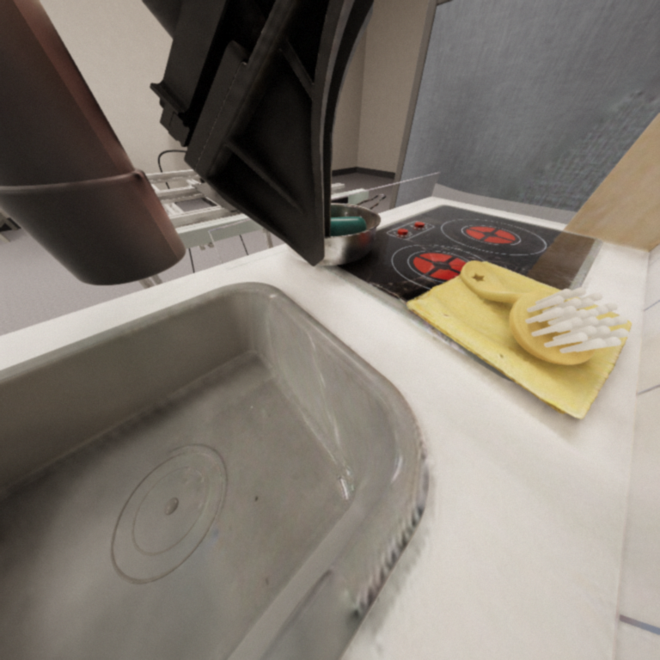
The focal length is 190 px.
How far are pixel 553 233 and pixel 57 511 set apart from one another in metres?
0.503

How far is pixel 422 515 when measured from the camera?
0.219 feet

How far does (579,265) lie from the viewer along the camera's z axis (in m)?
0.181

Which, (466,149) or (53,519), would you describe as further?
(466,149)

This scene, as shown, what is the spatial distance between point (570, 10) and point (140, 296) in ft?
1.914

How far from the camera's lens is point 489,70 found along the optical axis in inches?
11.89

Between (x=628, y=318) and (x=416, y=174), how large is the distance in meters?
0.462

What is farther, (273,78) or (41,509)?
(41,509)

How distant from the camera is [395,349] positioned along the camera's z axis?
0.393 ft

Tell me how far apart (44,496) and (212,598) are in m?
0.128

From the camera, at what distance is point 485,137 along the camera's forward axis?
33.8 cm

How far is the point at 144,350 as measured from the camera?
136 millimetres

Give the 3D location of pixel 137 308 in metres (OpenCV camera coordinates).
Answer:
(-0.147, -0.017, 0.148)

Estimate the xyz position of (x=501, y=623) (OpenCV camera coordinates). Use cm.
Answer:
(4.8, 8.2, 5.4)

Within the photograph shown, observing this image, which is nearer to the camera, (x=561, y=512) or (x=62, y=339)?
(x=561, y=512)

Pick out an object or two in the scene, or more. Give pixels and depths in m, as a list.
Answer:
- yellow brush (553, 323): 0.101 m

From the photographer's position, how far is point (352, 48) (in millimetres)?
103

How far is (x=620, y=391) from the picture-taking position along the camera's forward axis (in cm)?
10.0
